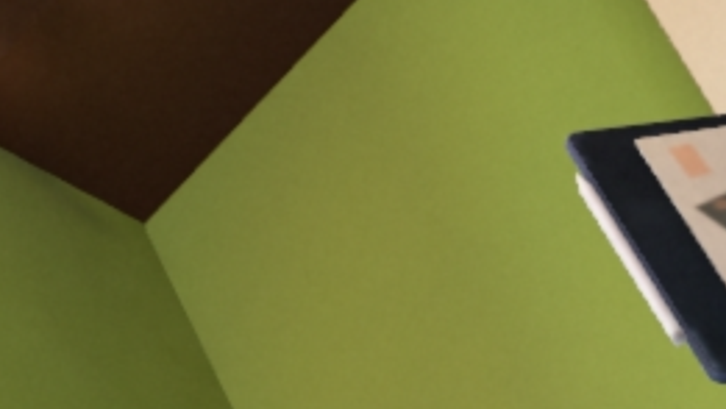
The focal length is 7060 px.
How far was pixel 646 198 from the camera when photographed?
4.142m

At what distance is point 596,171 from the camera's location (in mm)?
4162

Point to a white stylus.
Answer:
(652, 299)

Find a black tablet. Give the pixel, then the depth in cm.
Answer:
(613, 168), 416.6 cm

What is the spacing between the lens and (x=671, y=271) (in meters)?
4.082

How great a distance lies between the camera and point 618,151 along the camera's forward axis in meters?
4.181

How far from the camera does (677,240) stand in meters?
4.108

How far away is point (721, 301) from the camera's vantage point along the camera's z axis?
4060mm
